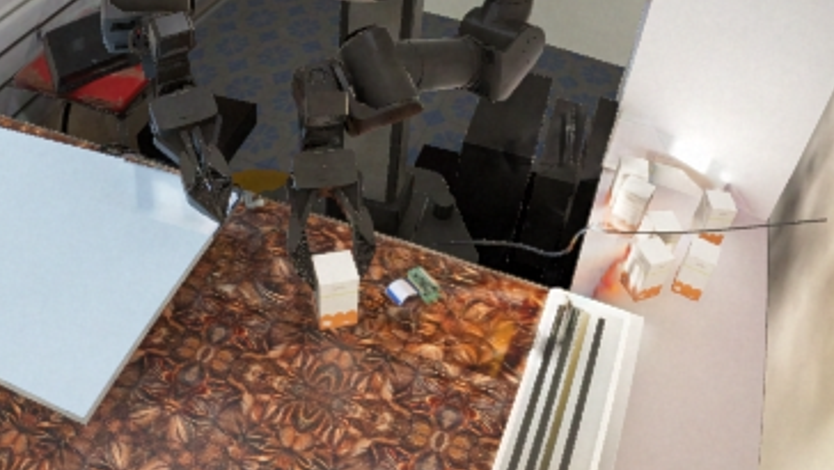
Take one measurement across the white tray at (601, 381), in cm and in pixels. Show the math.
Physical size: about 12.4 cm
Edge pixels: (520, 388), (609, 417)
Size in pixels = sqrt((609 - 520)^2 + (417 - 388)^2) = 94 px
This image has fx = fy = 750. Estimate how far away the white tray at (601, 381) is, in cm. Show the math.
Depth = focal length * physical size / size in pixels = 750 * 12.4 / 94 = 98.9 cm
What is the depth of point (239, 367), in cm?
95.1
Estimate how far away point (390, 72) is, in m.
0.933
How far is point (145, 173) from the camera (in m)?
1.044
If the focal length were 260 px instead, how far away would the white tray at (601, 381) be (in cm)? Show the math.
Depth = focal length * physical size / size in pixels = 260 * 12.4 / 94 = 34.3 cm
